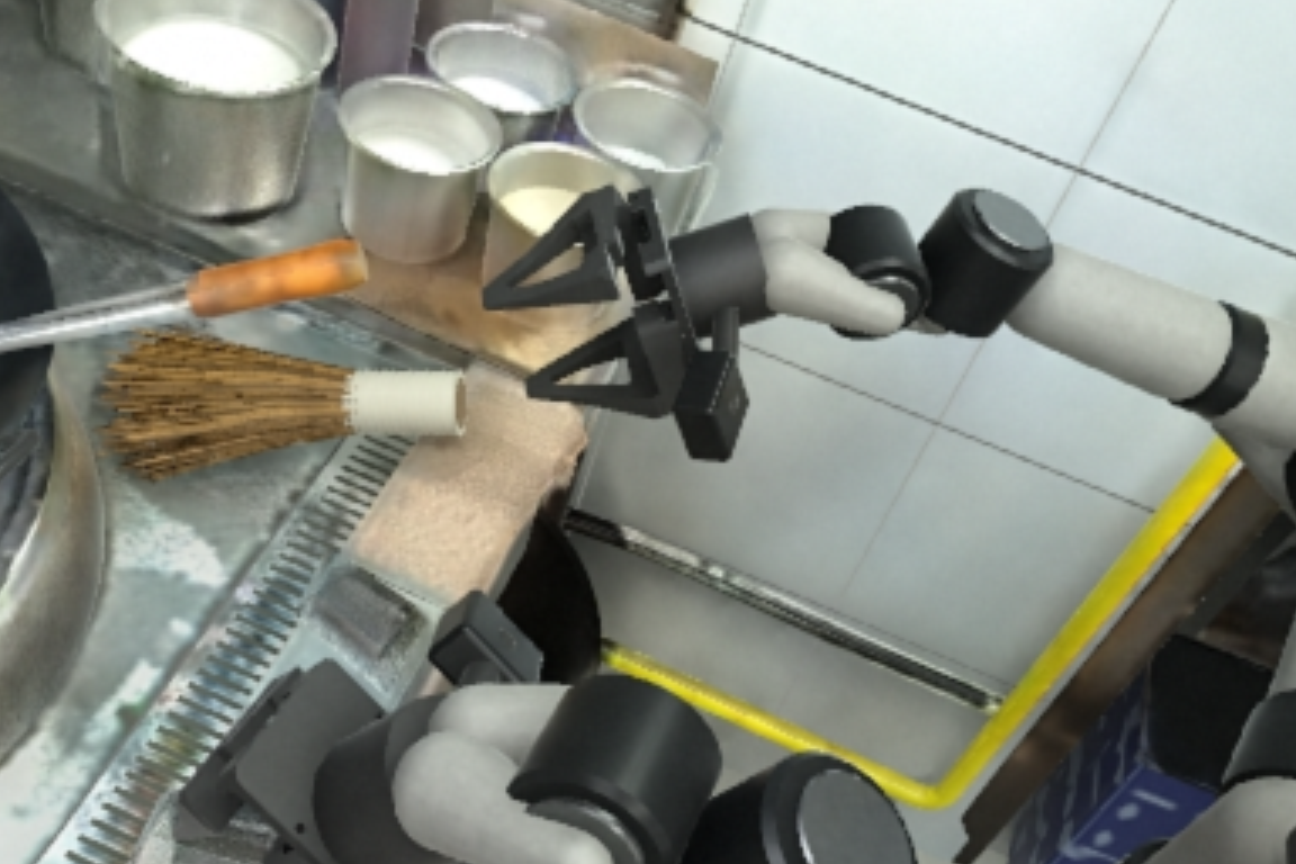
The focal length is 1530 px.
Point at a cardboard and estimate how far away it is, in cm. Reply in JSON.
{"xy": [572, 21], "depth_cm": 127.2}
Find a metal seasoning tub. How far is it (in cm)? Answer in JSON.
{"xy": [413, 183], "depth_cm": 113.1}
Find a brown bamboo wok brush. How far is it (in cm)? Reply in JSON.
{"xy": [187, 372], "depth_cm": 105.9}
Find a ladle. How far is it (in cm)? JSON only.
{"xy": [190, 302], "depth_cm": 82.9}
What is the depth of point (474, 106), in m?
1.189
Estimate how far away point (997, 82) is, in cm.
125.0
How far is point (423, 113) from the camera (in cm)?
120.9
